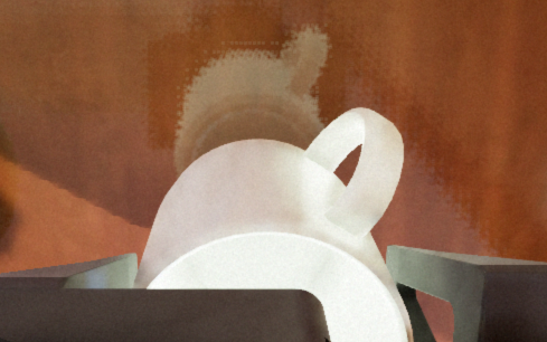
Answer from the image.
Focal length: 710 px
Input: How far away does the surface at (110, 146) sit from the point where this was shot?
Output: 11.4 inches
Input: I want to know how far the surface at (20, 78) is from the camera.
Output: 10.9 inches
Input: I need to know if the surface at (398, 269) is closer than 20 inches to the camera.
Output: Yes
